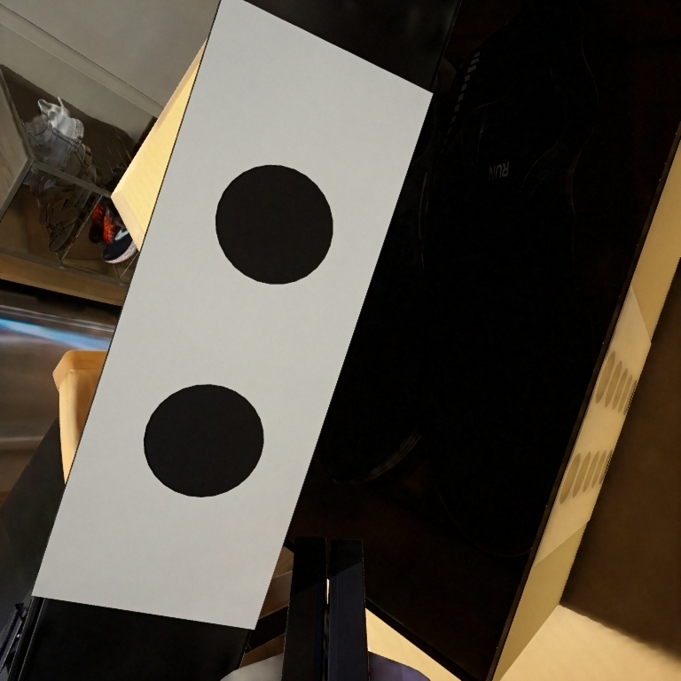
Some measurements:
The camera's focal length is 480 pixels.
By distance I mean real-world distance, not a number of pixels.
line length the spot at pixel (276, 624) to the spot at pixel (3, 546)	377 mm
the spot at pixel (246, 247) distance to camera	81 mm
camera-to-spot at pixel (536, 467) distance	238 mm
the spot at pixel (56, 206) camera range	1534 mm
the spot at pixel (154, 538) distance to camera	82 mm
